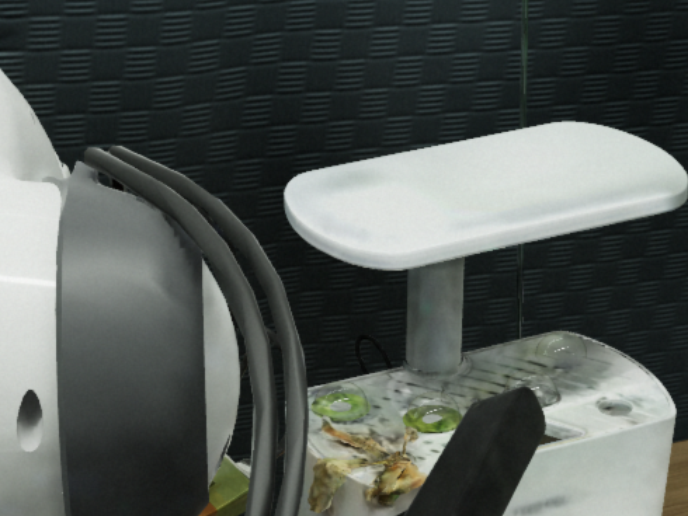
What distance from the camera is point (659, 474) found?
1381 millimetres

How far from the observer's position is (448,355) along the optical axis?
4.657ft

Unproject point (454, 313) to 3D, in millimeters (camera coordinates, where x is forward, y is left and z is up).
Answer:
(1409, -76, -38)

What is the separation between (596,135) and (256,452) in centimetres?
91.8

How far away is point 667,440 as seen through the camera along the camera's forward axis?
1.37 m

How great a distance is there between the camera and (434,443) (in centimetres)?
133.9

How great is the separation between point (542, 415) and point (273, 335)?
170mm

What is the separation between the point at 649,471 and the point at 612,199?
206mm

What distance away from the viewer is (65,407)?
524 millimetres

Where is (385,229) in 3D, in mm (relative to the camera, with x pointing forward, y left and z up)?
(1243, -25, 17)

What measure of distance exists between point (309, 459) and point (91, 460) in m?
0.81

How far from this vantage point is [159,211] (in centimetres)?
56.8

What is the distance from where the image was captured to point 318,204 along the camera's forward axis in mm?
1282

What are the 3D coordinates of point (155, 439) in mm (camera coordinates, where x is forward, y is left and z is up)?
(532, 50, -48)

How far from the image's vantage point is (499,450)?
96.7 centimetres

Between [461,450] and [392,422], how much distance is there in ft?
1.29

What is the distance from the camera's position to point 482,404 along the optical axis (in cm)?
102.5
